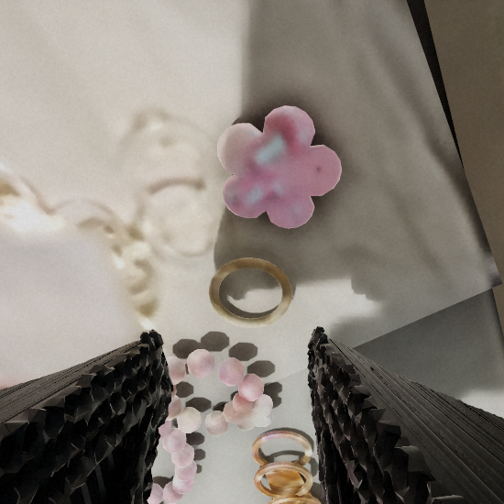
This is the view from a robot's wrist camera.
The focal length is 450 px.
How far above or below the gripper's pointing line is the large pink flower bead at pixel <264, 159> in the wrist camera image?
up 4.4 cm
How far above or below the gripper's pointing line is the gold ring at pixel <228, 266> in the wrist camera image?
up 1.5 cm
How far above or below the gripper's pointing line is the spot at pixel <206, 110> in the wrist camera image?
up 5.3 cm
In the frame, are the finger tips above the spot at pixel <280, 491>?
yes
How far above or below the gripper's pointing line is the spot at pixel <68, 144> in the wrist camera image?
up 4.6 cm
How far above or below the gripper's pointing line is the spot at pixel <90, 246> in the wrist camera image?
up 1.9 cm
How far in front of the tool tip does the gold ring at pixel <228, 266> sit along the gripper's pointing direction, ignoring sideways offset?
2.0 cm
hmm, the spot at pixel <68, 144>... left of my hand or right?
left
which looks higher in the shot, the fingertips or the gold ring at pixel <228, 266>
the gold ring at pixel <228, 266>
